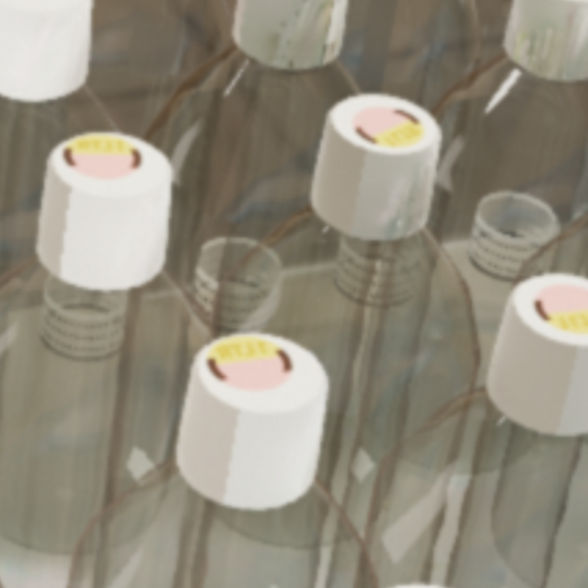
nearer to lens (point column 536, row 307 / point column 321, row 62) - point column 536, row 307
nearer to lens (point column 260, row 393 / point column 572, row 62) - point column 260, row 393
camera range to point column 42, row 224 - 539 millimeters
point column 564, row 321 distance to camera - 523 millimeters
